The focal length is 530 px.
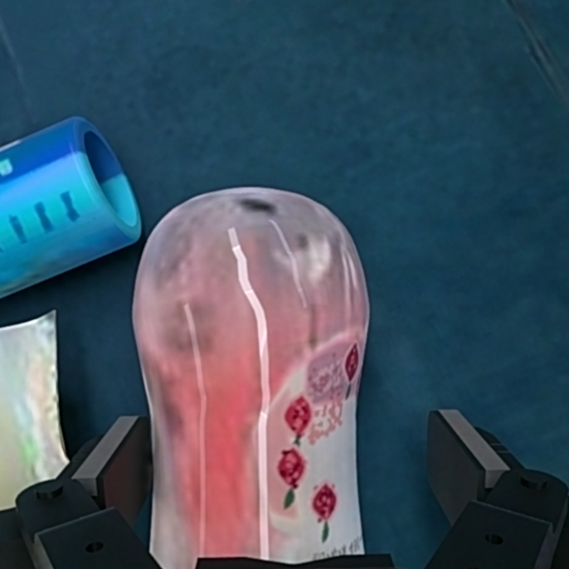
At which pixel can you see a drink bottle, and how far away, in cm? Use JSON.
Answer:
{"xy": [243, 326], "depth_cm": 12.6}

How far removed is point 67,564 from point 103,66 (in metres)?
0.198

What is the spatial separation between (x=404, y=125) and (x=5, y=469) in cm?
17.3

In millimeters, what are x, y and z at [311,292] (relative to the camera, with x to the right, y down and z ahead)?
(7, 2, 131)

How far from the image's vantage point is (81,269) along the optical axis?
0.670 feet

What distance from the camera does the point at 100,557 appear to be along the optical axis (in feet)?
0.238

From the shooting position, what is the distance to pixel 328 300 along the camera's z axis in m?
0.133

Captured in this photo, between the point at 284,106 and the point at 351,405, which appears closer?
the point at 351,405

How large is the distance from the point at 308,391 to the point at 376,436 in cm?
6.2

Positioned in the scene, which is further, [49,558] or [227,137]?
[227,137]

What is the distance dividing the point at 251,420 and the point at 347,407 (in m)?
0.029

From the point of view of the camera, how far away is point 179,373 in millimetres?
131

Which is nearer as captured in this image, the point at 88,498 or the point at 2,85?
the point at 88,498

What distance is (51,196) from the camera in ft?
0.534

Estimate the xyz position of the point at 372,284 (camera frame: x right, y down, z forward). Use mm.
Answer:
(32, 0, 190)

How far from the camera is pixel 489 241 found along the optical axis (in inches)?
7.40

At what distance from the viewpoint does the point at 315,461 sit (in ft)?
0.425

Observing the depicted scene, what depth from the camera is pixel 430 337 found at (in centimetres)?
18.4
